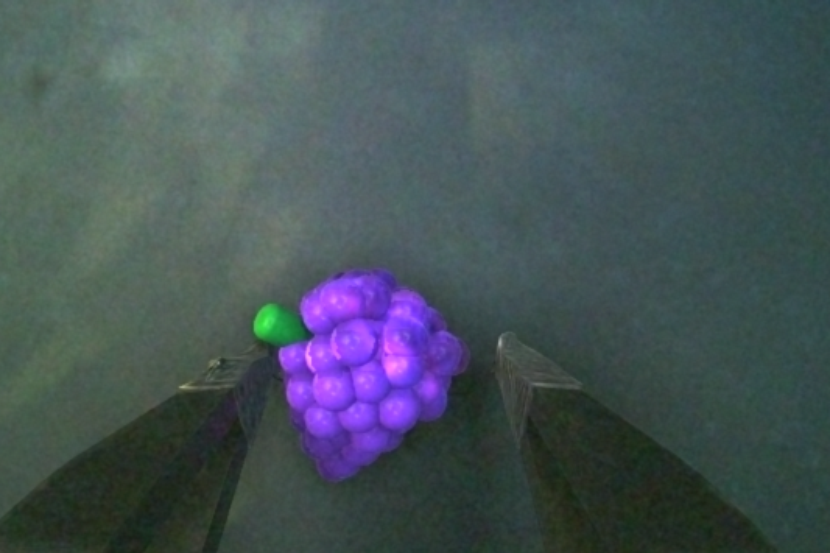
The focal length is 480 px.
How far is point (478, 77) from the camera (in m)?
0.158
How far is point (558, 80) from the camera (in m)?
0.159
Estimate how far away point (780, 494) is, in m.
0.168
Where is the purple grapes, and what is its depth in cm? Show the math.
Location: (358, 380)
Opposite edges: (288, 400), (446, 328)
Apparent size = sqrt((446 - 288)**2 + (400 - 328)**2) = 174 px
Physical size ~ 4.5 cm
Distance = focal length * physical size / apparent size = 480 * 4.5 / 174 = 12.4 cm
